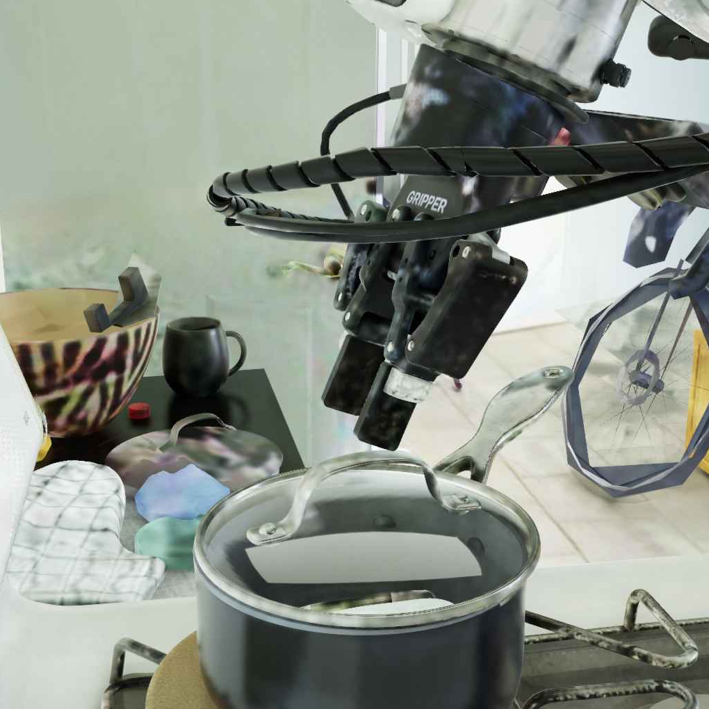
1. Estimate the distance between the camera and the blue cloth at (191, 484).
49.7 inches
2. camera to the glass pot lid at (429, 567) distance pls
19.4 inches
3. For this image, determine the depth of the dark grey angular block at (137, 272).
57.5 inches
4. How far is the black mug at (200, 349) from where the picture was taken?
62.7 inches
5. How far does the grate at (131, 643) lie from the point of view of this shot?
24.5 inches
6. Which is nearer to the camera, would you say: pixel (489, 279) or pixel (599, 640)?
pixel (489, 279)
